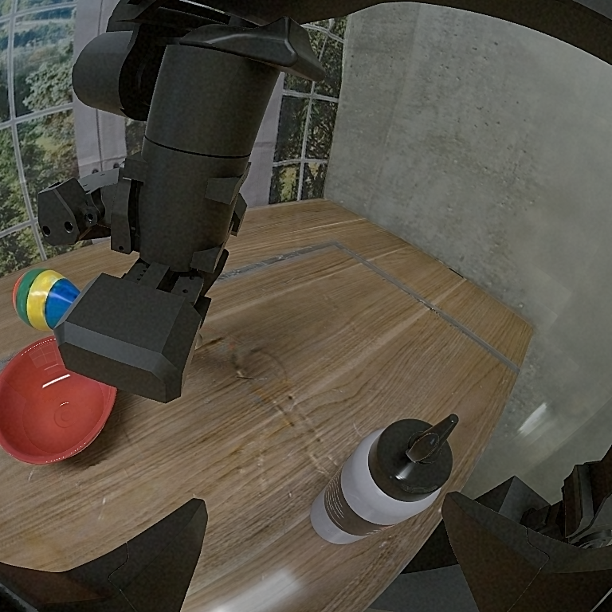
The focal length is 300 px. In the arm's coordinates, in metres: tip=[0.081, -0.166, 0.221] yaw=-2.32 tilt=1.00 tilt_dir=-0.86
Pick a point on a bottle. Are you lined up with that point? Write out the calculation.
Bottle: at (351, 498)
Where the gripper would land if lowered straight down: (276, 552)
Offset right in the image ≈ 0.033 m
Offset up in the image ≈ 0.026 m
Image right, in the arm's axes = (cos(yaw), sin(yaw)) = (cos(-2.32), sin(-2.32)) = (-0.681, -0.732)
Image up, in the arm's axes = (-sin(yaw), cos(yaw)) = (0.732, -0.681)
Move = offset right × image right + offset up × image up = 0.033 × (-0.681, -0.732) + 0.026 × (0.732, -0.681) = (-0.003, -0.042) m
Target = tip + move = (0.081, -0.166) + (-0.003, -0.042) = (0.078, -0.208) m
Length of the move = √((-0.003)² + (-0.042)²) = 0.042 m
Lined up (within 0.02 m)? 0.042 ≥ 0.02, so no
